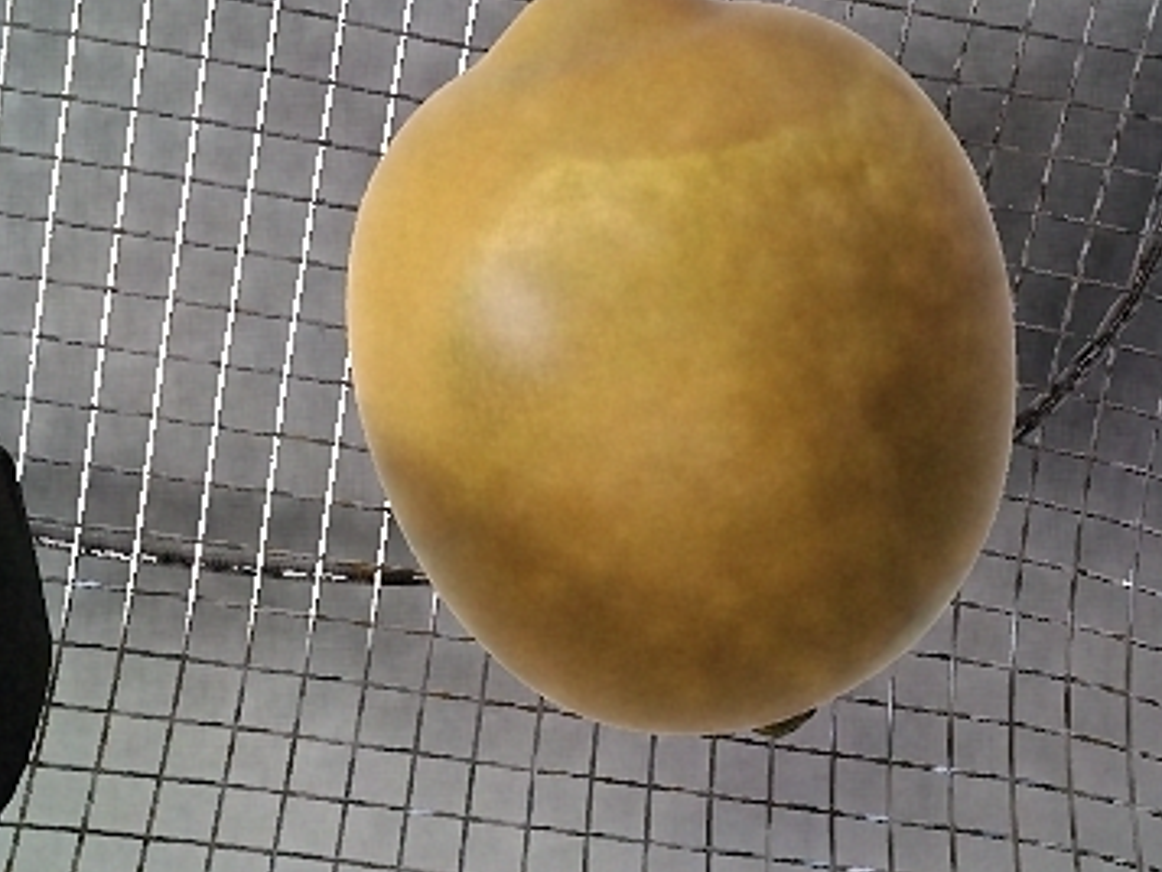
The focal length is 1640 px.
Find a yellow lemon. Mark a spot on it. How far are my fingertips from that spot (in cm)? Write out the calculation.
Where the fingertips would meet: at (655, 538), depth ≈ 12.7 cm
Yellow lemon: at (610, 457), depth ≈ 11.6 cm
Ahead = object depth − fingertip depth = 11.6 − 12.7 = -1.1 cm
Right of the fingertips ≈ -0.3 cm
Down from the fingertips ≈ -0.7 cm
Straight-line distance = √(ahead² + right² + down²) = √((-1.1)² + (-0.3)² + (-0.7)²) = 1.3 cm
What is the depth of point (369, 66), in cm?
17.5
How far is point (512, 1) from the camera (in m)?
0.175
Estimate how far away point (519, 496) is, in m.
0.120
